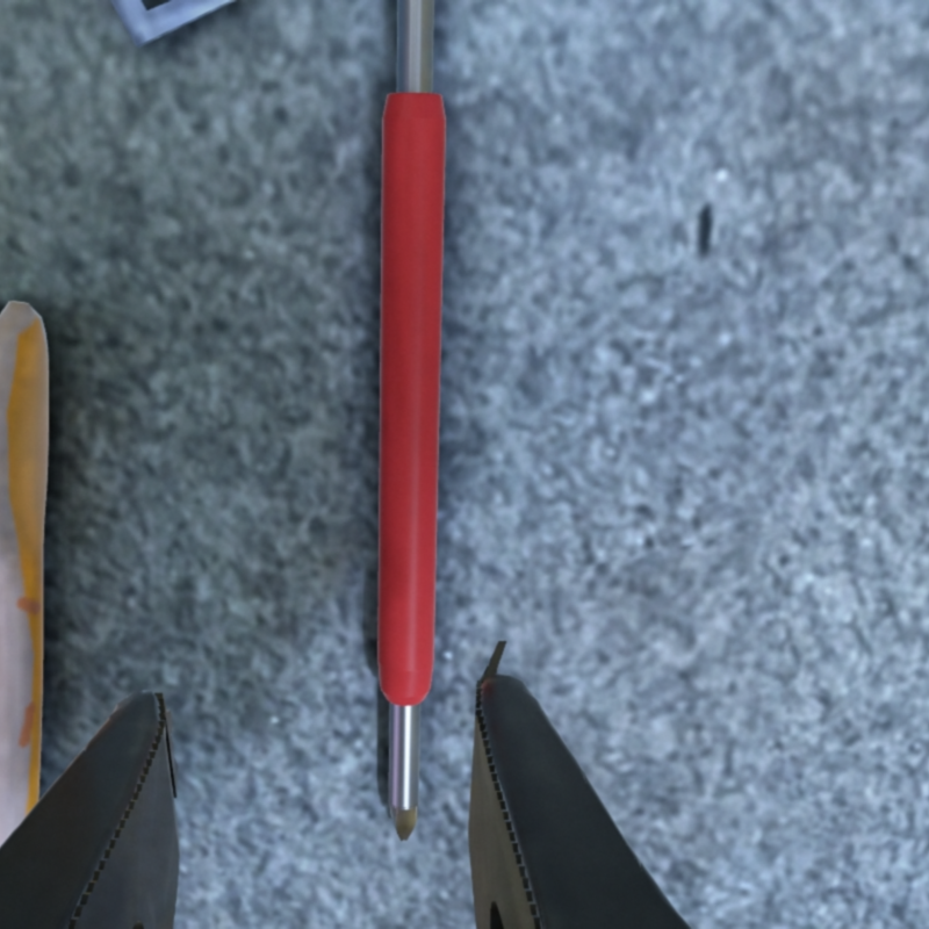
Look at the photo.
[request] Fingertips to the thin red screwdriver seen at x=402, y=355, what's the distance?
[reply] approximately 40 mm
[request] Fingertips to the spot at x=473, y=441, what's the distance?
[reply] approximately 39 mm
